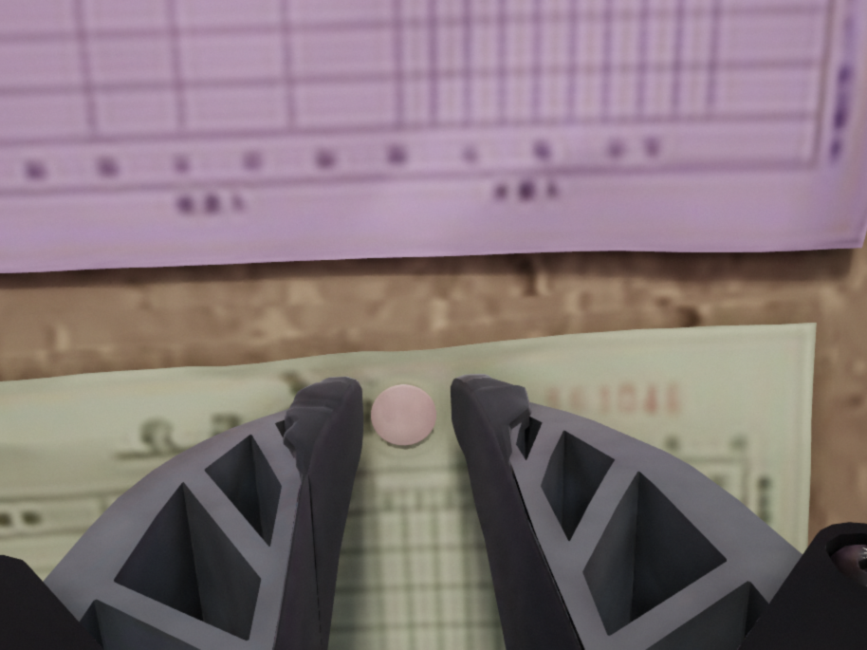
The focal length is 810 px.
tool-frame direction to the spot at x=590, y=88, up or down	up
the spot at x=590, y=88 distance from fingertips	6 cm
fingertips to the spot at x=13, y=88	7 cm
